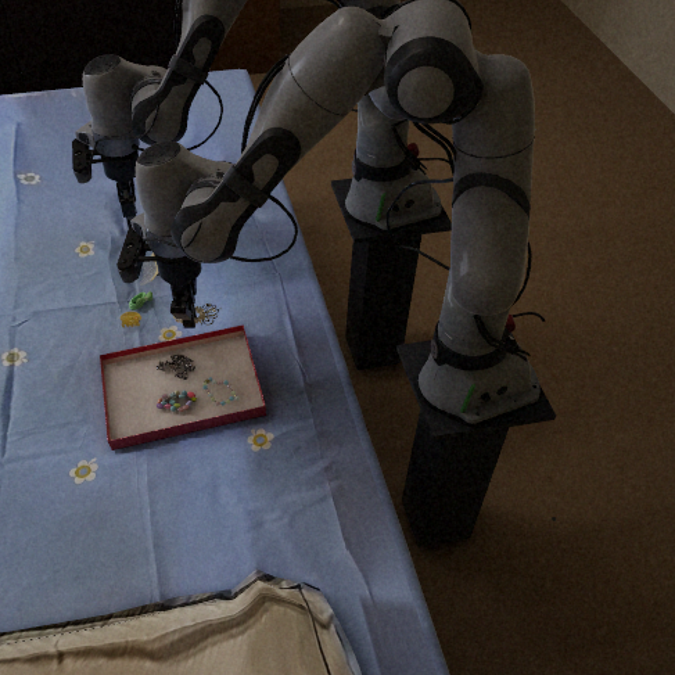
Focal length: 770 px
distance camera to the point at column 659, row 280 (centimetres) ... 251
point-to-point distance the point at column 334, row 343–the point at column 476, row 649 (centimetres) ... 74
camera-to-red open box tray @ column 133, row 419 distance (centimetres) ... 138
dist the red open box tray @ column 133, row 419 to the point at column 501, row 417 (centimetres) ... 67
the point at column 164, row 139 range from camera (centimetres) ... 142
camera depth of the point at column 501, row 417 (centimetres) ... 142
depth at the point at column 130, row 657 (centimetres) ... 102
farther one between the point at column 499, row 288 and the point at column 476, row 649 ... point at column 476, row 649
